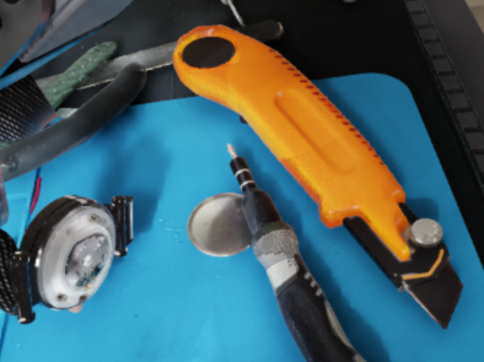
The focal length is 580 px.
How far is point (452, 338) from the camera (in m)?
0.181
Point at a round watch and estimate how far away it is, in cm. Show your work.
Position in the image: (68, 279)
Edges: (57, 307), (97, 208)
Size in the image = sqrt((97 - 57)^2 + (307 - 208)^2) = 107 px
Real size: about 3.1 cm
Depth = focal length * real size / size in the image = 580 * 3.1 / 107 = 16.8 cm
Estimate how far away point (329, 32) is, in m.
0.293
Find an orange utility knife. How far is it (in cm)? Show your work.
Position in the image: (249, 80)
Edges: (306, 190), (362, 135)
Size in the image = sqrt((362 - 306)^2 + (190 - 135)^2) = 78 px
Real size: about 3.1 cm
Depth = focal length * real size / size in the image = 580 * 3.1 / 78 = 23.1 cm
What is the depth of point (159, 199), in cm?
22.6
